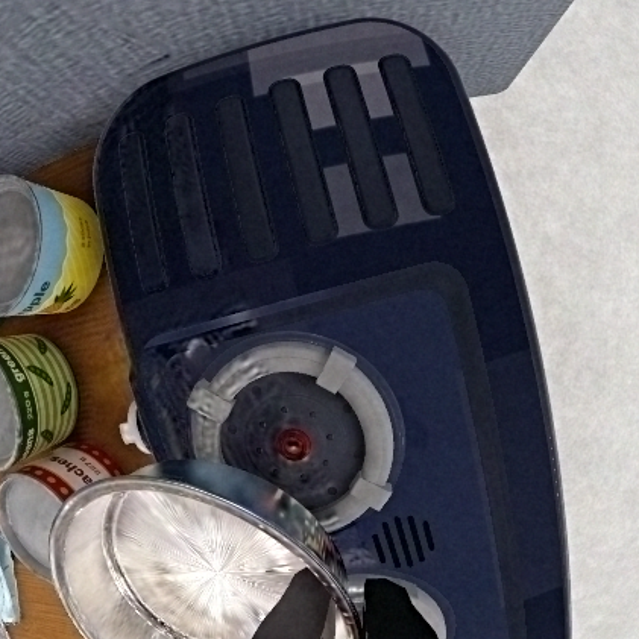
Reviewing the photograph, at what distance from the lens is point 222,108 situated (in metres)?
0.159

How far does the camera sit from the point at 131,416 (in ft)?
0.610

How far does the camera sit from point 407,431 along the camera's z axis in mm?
164

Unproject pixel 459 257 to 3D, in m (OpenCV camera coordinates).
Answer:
(0.054, -0.024, 0.156)

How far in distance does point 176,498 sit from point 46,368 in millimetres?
124

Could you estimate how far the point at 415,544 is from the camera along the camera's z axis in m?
0.167

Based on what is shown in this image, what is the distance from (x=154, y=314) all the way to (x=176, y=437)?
0.053m

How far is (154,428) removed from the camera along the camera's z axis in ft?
0.558

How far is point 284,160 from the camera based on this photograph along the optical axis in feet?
0.523

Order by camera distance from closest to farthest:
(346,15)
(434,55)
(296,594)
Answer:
(296,594) → (434,55) → (346,15)

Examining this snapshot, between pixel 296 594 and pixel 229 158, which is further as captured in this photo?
pixel 229 158

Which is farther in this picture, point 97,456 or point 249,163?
point 97,456

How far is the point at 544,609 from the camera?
0.161m

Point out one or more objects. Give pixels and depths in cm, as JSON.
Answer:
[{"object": "pineapple can", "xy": [56, 275], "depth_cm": 17.5}, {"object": "green striped can", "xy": [52, 369], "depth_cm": 19.9}]

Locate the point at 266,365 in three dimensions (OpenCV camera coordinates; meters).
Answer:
(-0.020, 0.017, 0.158)

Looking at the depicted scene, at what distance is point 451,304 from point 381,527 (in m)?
0.099

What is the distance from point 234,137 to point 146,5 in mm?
71

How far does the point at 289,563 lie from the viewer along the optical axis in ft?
0.402
